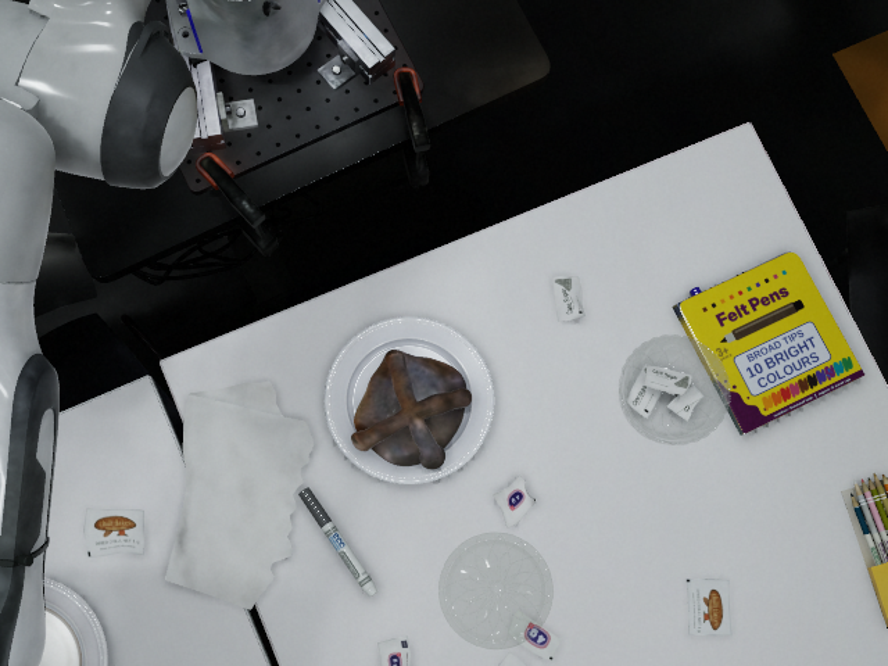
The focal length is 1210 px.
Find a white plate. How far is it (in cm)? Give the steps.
Position in the image: (342, 383)
Endpoints: (324, 400), (493, 400)
Size in the image = 493 − 324 = 169 px
Physical size ≈ 18.9 cm
Distance = focal length × physical size / size in the image = 1210 × 18.9 / 169 = 135.3 cm
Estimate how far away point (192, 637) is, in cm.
129.9
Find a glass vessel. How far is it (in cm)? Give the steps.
Position in the image: (683, 350)
Endpoints: (618, 384), (729, 395)
Size in the image = √((729 − 618)² + (395 − 384)²) = 112 px
Physical size ≈ 12.3 cm
Distance = focal length × physical size / size in the image = 1210 × 12.3 / 112 = 132.9 cm
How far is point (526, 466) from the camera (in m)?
1.358
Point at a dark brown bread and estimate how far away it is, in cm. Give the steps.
Position in the image: (414, 387)
Endpoints: (388, 461), (434, 359)
Size in the image = √((434 − 388)² + (461 − 359)²) = 112 px
Physical size ≈ 12.6 cm
Distance = focal length × physical size / size in the image = 1210 × 12.6 / 112 = 136.1 cm
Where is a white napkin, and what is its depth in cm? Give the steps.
Position in the image: (253, 500)
Endpoints: (228, 602), (254, 383)
Size in the image = √((254 − 228)² + (602 − 383)²) = 221 px
Physical size ≈ 24.1 cm
Distance = focal length × physical size / size in the image = 1210 × 24.1 / 221 = 132.0 cm
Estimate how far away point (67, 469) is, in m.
1.335
